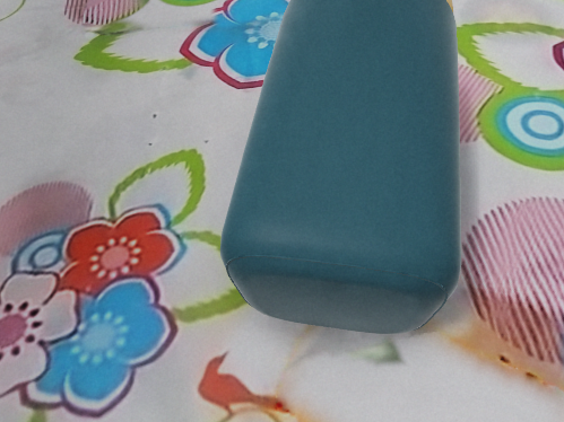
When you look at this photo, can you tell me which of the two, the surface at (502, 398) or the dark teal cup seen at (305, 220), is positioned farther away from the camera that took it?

The surface at (502, 398)

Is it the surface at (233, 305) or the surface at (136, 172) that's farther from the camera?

The surface at (136, 172)

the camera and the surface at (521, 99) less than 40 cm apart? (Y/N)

Y

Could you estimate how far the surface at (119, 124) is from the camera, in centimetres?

18.1 cm

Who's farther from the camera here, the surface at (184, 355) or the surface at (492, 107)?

The surface at (492, 107)

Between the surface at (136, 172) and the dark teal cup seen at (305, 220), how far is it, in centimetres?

11.2 cm

